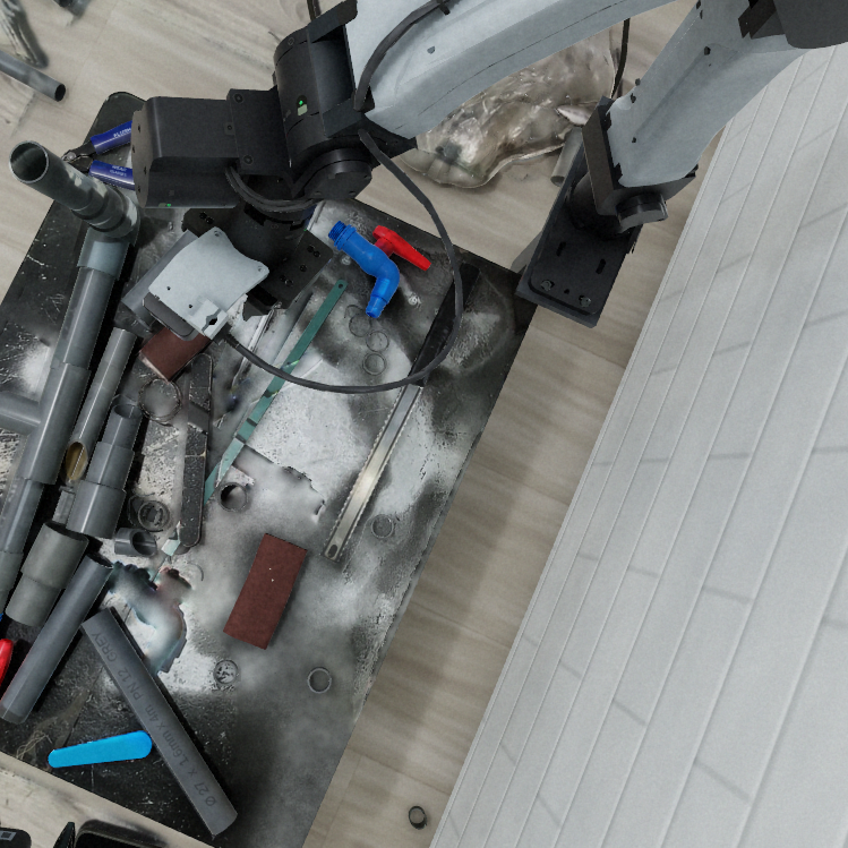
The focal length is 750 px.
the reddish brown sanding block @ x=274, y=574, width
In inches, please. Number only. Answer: 1.6
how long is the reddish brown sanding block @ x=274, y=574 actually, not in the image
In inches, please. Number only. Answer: 3.8
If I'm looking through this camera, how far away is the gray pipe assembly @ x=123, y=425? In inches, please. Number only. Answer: 26.2
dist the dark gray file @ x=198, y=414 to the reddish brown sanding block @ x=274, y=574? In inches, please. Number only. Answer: 6.3
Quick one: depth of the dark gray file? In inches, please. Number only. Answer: 27.2
